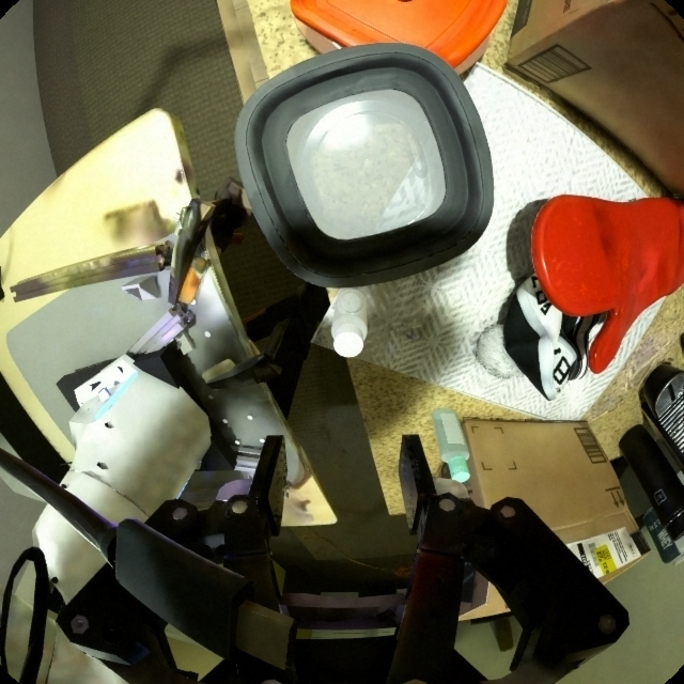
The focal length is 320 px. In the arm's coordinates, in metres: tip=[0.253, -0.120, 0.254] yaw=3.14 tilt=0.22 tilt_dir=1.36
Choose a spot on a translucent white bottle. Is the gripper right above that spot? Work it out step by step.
Translucent white bottle: pixel (351, 299)
Spot straight below the gripper: (352, 270)
Gap right in the image ≈ -0.001 m
Gap up in the image ≈ -0.020 m
Image right, in the arm's axes = (cos(yaw), sin(yaw)) = (cos(3.14), sin(3.14)) = (-1.000, 0.002)
Image up, in the arm's axes = (-sin(yaw), cos(yaw)) = (-0.002, -1.000)
Move = gap right × image right + gap up × image up = -0.001 × (-1.000, 0.002) + (-0.020) × (-0.002, -1.000) = (0.001, 0.020) m
Goal = tip + move = (0.253, -0.120) + (0.001, 0.020) = (0.254, -0.100) m
Distance to move = √(0.001² + 0.020²) = 0.02002 m
Lined up (within 0.02 m)? 0.02002 ≥ 0.02, so no
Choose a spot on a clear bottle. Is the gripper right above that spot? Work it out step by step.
Clear bottle: pixel (449, 445)
Spot straight below the gripper: (352, 270)
Gap right in the image ≈ 0.126 m
Gap up in the image ≈ -0.196 m
Image right, in the arm's axes = (cos(yaw), sin(yaw)) = (cos(3.14), sin(3.14)) = (-1.000, 0.002)
Image up, in the arm's axes = (-sin(yaw), cos(yaw)) = (-0.002, -1.000)
Move = gap right × image right + gap up × image up = 0.126 × (-1.000, 0.002) + (-0.196) × (-0.002, -1.000) = (-0.126, 0.196) m
Goal = tip + move = (0.253, -0.120) + (-0.126, 0.196) = (0.127, 0.076) m
Distance to move = √((-0.126)² + 0.196²) = 0.233 m
Lined up (within 0.02 m)? 0.233 ≥ 0.02, so no
